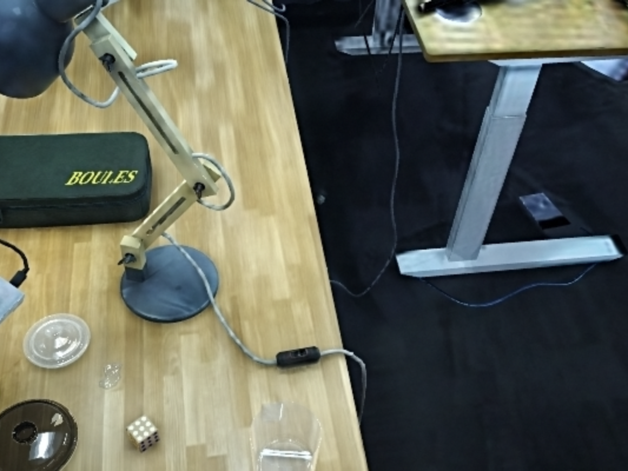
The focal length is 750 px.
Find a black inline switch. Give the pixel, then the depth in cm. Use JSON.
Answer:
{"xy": [308, 357], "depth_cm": 107.1}

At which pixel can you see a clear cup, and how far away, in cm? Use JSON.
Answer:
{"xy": [281, 435], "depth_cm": 99.4}

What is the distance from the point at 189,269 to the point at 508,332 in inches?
45.17

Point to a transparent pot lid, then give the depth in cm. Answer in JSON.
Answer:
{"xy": [6, 436], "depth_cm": 96.8}

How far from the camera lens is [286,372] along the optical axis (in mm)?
1074

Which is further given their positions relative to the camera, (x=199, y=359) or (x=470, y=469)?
(x=470, y=469)

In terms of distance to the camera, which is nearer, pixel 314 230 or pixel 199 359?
pixel 199 359

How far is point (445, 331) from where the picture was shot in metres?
2.032

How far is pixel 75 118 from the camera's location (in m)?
1.419

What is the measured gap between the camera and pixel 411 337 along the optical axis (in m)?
2.014

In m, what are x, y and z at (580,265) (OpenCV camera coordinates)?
(0.789, 0.089, 2.212)

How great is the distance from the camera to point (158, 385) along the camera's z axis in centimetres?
105.0

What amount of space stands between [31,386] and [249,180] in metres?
0.506

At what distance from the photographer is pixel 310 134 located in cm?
254.3

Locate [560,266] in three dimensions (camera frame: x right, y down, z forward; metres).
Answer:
(0.728, 0.092, 2.205)

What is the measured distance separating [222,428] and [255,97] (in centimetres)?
71.6

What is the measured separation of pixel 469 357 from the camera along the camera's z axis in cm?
198.0

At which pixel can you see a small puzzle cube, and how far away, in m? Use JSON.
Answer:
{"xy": [145, 430], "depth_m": 0.973}

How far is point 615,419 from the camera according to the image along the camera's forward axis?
1.878 meters

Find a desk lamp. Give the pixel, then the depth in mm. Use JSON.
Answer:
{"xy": [2, 58], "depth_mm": 831}

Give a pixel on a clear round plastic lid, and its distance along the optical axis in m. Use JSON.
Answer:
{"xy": [58, 344], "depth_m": 1.065}

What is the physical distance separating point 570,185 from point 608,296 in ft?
1.479

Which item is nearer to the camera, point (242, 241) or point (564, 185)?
point (242, 241)
